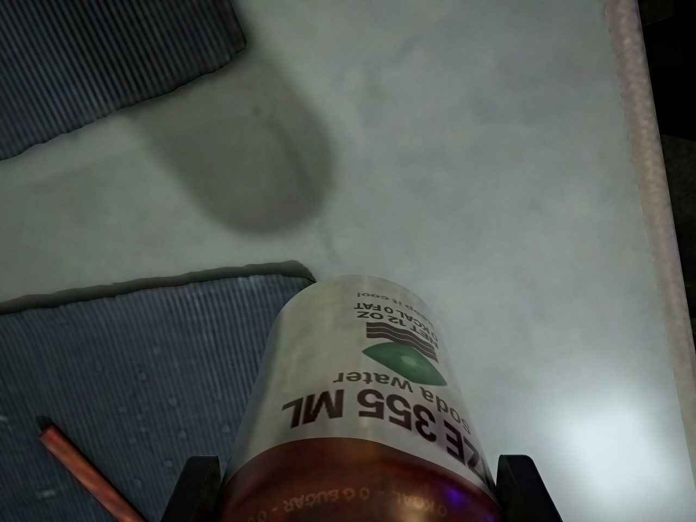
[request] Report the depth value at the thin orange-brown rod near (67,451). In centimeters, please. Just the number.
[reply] 30.1
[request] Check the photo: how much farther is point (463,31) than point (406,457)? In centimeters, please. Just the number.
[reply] 13.2
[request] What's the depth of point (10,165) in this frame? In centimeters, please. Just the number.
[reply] 26.5
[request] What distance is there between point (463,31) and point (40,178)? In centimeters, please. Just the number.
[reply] 19.8
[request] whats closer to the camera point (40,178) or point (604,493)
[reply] point (40,178)
